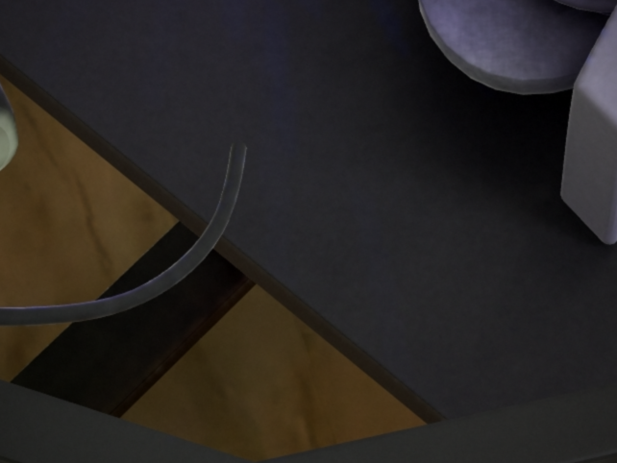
which one is more distant point (504, 330) or point (176, 331)
Point (176, 331)
Would you say point (243, 370) sits under 10 feet away from the camera? Write 1 for yes and 0 for no.
1
Tell me whether point (382, 281) is closer to the camera than point (139, 429). Write 1 for yes and 0 for no.
0
depth from camera for point (111, 356)
5.7 feet
Range to point (372, 395)?
6.0 feet
how far is point (504, 330) from point (139, 429) in real life
1.0 feet
